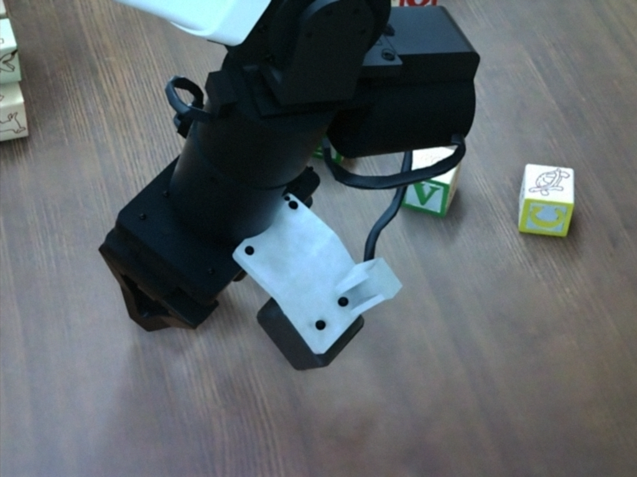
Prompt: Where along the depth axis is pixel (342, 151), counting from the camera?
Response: 72.9cm

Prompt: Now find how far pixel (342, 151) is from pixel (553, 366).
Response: 19.8cm

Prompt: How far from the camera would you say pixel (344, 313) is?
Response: 76.8cm

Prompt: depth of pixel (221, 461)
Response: 78.4cm

